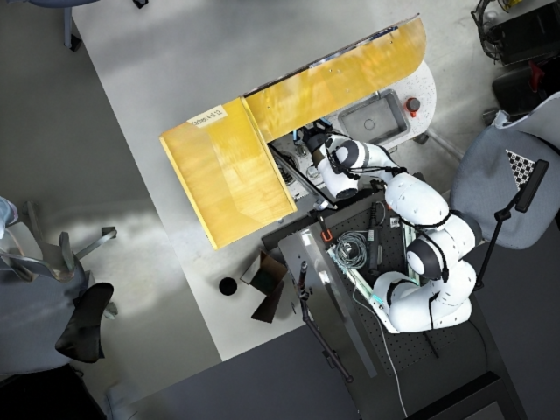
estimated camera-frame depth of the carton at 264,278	278cm
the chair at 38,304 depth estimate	222cm
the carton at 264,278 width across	16cm
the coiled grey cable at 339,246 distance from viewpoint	218cm
